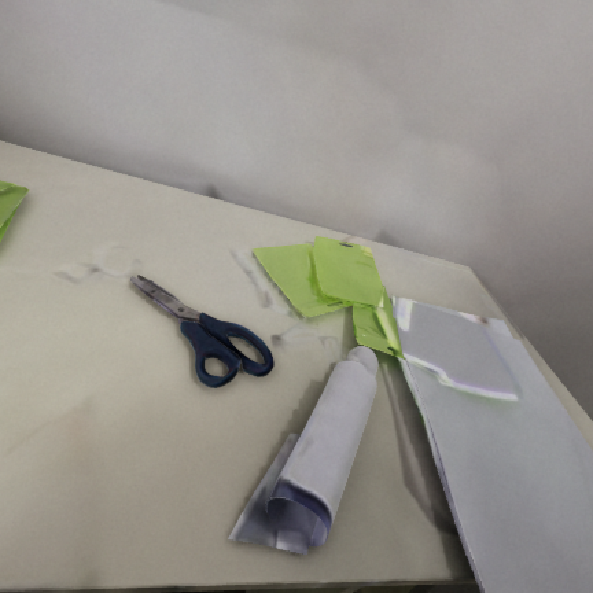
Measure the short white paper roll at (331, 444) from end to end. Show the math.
Actual size ≈ 18.4 cm
Edges: (272, 547), (378, 364)
Size in pixels = √((378 - 272)² + (547 - 364)²) = 211 px
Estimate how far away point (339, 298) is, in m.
0.446
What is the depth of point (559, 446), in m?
0.391
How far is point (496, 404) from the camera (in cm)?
40.3
